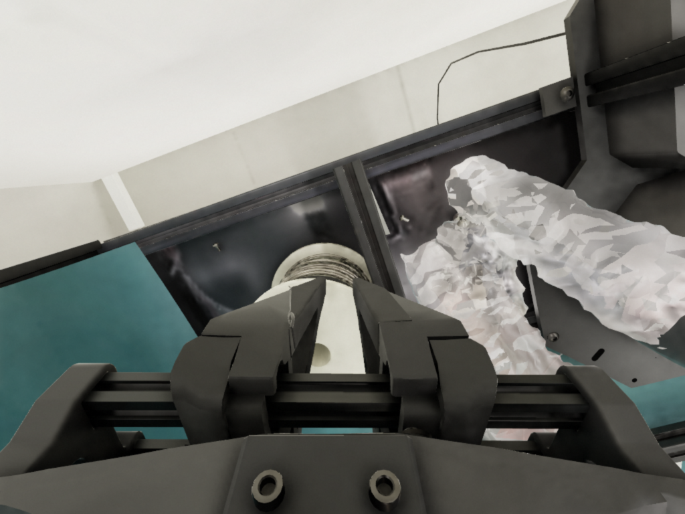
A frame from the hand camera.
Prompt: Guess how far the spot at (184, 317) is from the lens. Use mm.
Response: Maybe 269 mm.

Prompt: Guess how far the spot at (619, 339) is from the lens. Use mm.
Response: Maybe 243 mm.

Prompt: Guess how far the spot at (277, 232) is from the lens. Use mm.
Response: Maybe 268 mm.

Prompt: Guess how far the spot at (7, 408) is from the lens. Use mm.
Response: Maybe 160 mm.

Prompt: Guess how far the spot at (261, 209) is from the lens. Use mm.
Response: Maybe 242 mm.

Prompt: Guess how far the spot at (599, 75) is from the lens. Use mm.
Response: Maybe 183 mm.

